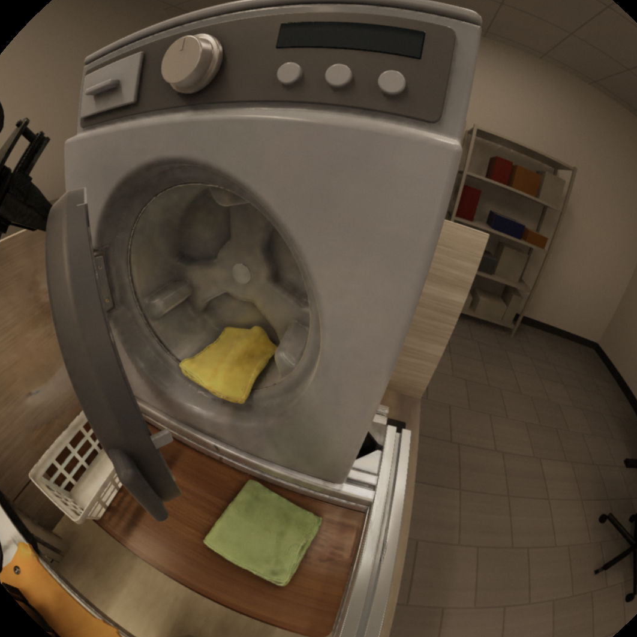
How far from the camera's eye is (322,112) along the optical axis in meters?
0.15

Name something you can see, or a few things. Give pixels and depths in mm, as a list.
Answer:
- yellow cloth (249,351): 346 mm
- washing machine door (149,470): 115 mm
- washing machine dial (188,59): 129 mm
- washing machine soap drawer (120,77): 155 mm
- green cloth (265,535): 266 mm
- white basket (89,490): 252 mm

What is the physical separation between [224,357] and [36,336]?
0.27 m

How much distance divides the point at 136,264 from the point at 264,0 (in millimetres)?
297

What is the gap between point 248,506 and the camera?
295 mm

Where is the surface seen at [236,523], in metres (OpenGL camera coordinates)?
(-0.098, -0.237, -0.273)

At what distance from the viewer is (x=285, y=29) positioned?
0.12 meters

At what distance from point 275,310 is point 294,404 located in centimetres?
12.7

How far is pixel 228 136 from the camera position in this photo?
156mm

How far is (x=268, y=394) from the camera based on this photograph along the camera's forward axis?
30.1 cm

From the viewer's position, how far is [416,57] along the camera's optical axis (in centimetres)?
11.4

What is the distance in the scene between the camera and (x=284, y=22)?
0.391 ft

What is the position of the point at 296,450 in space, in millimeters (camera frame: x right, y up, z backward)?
(-25, -141, -292)

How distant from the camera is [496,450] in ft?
4.46

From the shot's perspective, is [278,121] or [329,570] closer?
[278,121]

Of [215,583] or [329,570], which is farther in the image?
[329,570]

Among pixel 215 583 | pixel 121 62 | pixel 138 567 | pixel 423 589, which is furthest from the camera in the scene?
pixel 423 589

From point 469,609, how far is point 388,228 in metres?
1.41
